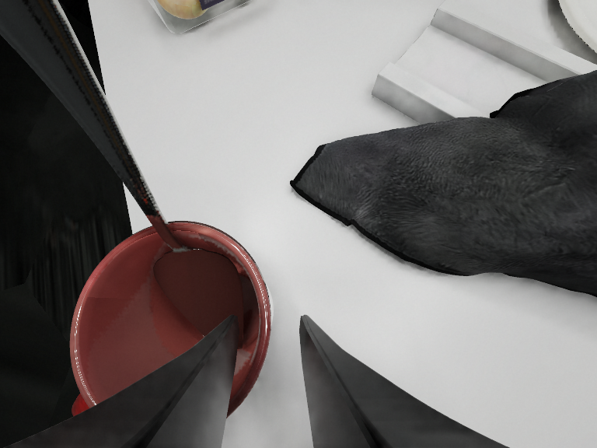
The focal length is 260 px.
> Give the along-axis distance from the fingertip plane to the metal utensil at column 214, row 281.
40 mm
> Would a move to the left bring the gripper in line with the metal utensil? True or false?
True
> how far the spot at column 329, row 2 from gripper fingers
345 mm
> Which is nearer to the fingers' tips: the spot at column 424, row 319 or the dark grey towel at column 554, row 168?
The spot at column 424, row 319
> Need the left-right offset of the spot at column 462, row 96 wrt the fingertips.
Right 170 mm
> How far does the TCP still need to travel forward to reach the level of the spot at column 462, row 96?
194 mm
